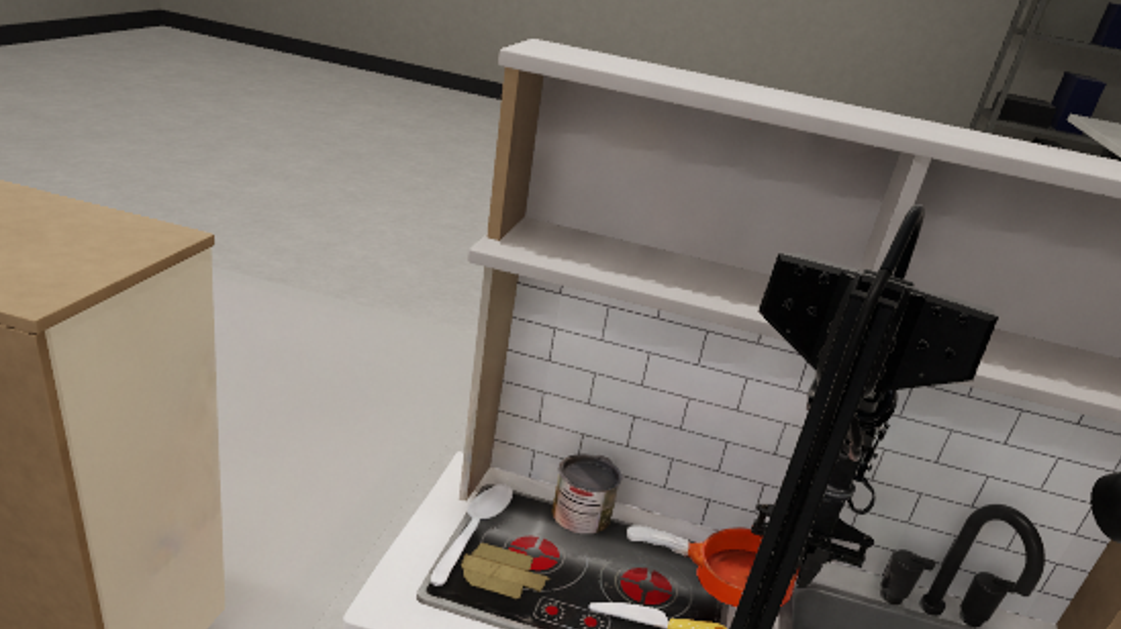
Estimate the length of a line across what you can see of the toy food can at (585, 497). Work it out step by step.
True size: about 8.4 cm
Endpoints: (581, 532), (592, 455)
Size in the image = sqrt((592 - 581)^2 + (532 - 455)^2) = 78 px
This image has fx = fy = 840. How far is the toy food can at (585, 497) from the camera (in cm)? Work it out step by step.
Depth = focal length * true size / size in the image = 840 * 8.4 / 78 = 90.5 cm
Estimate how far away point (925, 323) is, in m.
0.390
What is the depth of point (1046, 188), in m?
0.671
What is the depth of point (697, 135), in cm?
71.6
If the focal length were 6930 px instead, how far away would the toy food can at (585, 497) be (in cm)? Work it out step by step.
Depth = focal length * true size / size in the image = 6930 * 8.4 / 78 = 746.3 cm
